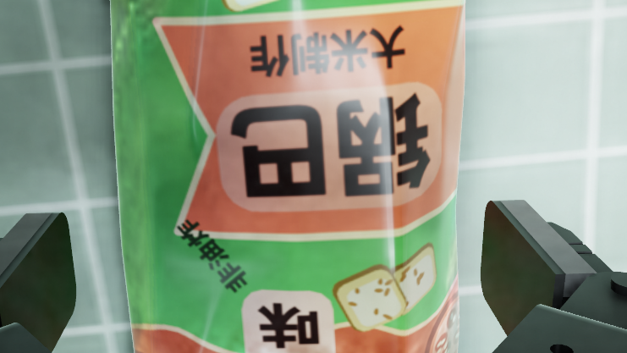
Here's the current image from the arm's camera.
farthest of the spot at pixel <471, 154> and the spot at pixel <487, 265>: The spot at pixel <471, 154>.
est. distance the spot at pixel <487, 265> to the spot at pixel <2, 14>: 134mm.
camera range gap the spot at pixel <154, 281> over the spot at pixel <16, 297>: 57mm.
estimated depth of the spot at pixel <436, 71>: 159mm.
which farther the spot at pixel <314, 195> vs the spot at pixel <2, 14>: The spot at pixel <2, 14>.
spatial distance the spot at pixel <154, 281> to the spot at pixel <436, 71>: 83mm.
